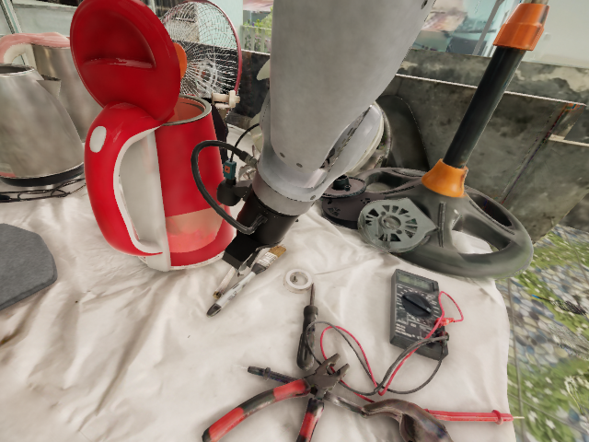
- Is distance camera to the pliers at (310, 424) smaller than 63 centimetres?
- Yep.
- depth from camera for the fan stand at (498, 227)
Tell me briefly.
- Looks like 58.5 centimetres.
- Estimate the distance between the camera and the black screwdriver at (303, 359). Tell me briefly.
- I'd say 32.5 centimetres.
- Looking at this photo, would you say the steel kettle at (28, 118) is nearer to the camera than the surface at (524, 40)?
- Nope.
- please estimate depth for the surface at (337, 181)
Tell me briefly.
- The surface at (337, 181) sits about 63.8 centimetres away.
